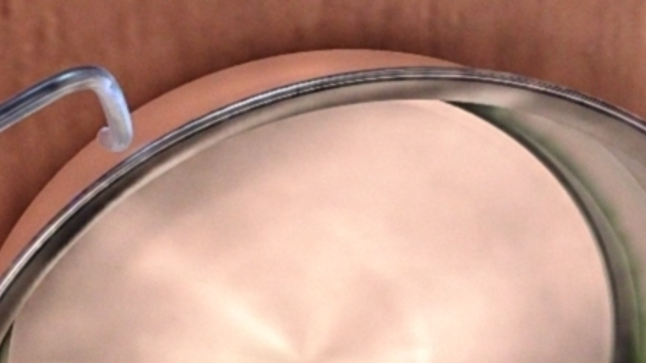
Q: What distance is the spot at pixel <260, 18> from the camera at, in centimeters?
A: That's 17.1 cm.
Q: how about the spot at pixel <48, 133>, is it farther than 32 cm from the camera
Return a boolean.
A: False
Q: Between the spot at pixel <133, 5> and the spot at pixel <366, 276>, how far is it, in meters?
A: That's roughly 0.045 m.
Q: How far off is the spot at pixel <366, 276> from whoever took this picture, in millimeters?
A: About 185 mm from the camera.
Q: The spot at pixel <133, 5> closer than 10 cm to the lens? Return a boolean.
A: False
